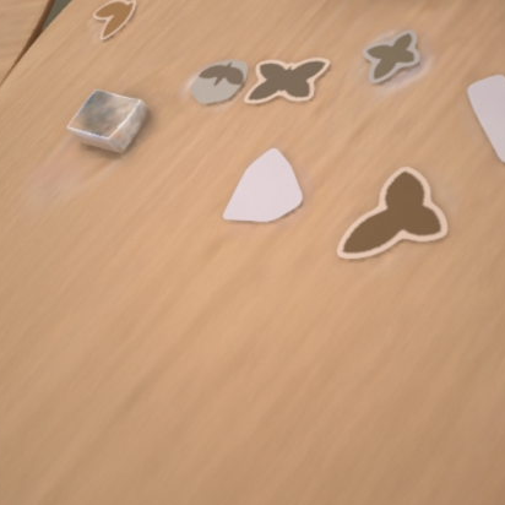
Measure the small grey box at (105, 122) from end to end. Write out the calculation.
Physical span ≈ 5.3 cm
Opposite edges: (91, 144), (123, 96)
Apparent span = √((123 - 91)² + (144 - 96)²) = 58 px
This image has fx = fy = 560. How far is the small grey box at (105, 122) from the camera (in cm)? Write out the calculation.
Depth = focal length · physical span / apparent span = 560 · 5.3 / 58 = 51.2 cm
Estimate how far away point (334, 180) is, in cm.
39.3
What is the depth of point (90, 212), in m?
0.479
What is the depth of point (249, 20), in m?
0.526
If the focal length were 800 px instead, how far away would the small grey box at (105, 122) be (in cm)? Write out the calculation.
Depth = focal length · physical span / apparent span = 800 · 5.3 / 58 = 73.1 cm
